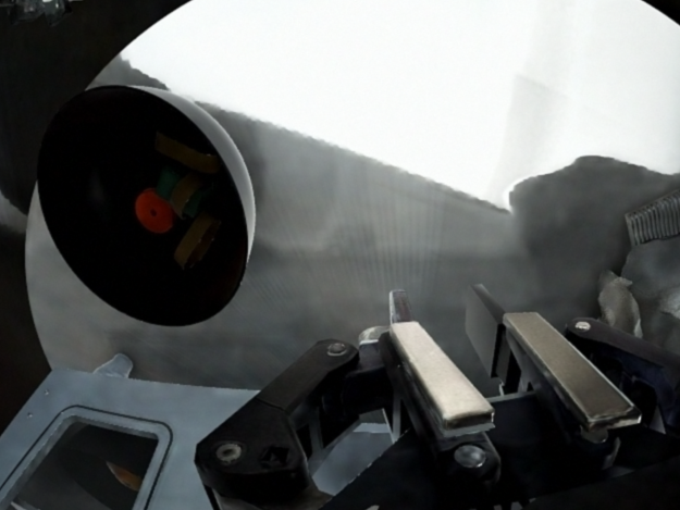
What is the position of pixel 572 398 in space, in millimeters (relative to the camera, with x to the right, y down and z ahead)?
(44, 28, 67)

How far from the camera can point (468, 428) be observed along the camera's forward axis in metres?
0.065

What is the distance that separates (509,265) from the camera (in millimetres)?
287

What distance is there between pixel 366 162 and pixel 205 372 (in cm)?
27.8

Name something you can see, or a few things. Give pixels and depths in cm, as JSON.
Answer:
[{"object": "long brown band", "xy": [183, 152], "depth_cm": 25.7}]

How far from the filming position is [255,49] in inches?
9.41

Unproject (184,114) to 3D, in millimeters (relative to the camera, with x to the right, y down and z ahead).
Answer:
(-82, -73, 200)

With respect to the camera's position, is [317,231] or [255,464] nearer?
[255,464]

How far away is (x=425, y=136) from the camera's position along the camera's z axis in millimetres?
251

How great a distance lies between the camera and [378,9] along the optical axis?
0.215 metres

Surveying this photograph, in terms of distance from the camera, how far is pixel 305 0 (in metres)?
0.219

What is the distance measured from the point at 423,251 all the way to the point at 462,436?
0.228m

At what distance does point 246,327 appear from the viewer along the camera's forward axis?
36.1 centimetres

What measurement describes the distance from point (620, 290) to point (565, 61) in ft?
0.522

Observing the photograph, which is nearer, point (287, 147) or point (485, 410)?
point (485, 410)

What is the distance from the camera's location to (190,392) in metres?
0.309

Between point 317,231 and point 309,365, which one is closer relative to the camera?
point 309,365

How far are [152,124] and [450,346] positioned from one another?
292 mm
